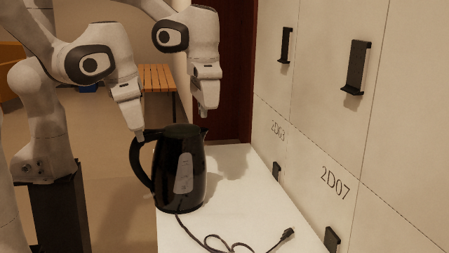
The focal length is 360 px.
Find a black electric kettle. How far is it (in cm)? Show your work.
Pixel: (177, 168)
Opposite edges: (166, 209), (169, 124)
Apparent size = √((169 - 166)² + (209 - 124)²) = 85 px
Real size ≈ 23.1 cm
Depth = focal length × real size / apparent size = 360 × 23.1 / 85 = 97.8 cm
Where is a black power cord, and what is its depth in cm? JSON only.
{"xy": [189, 233], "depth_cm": 88.4}
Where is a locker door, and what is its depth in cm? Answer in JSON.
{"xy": [342, 112], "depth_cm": 77.7}
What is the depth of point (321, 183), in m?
0.89
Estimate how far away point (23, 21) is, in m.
0.78
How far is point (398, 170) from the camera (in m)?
0.61
